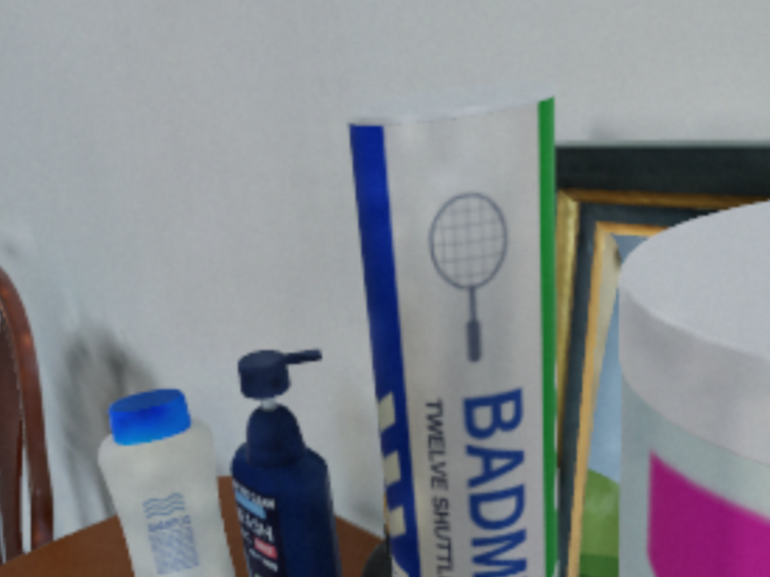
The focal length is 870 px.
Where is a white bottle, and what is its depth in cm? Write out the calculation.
Location: (158, 427)
Edges: (123, 534), (220, 515)
Apparent size = √((220 - 123)² + (534 - 515)²) = 99 px
Real size ≈ 7.1 cm
Distance from the camera = focal length × real size / apparent size = 870 × 7.1 / 99 = 62.4 cm
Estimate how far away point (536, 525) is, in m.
0.330
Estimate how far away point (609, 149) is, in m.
0.422
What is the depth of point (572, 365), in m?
0.479
